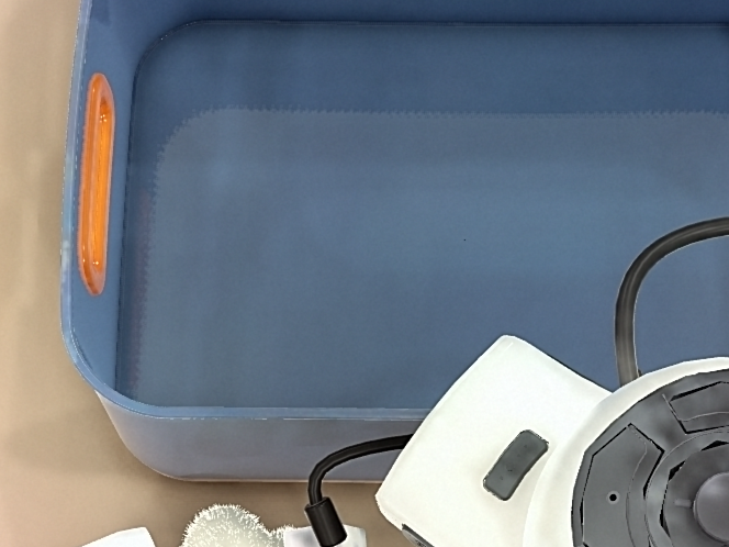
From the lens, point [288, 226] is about 114 cm away.
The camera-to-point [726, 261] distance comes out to 114 cm.
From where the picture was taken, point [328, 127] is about 116 cm away.
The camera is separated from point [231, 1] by 117 cm.
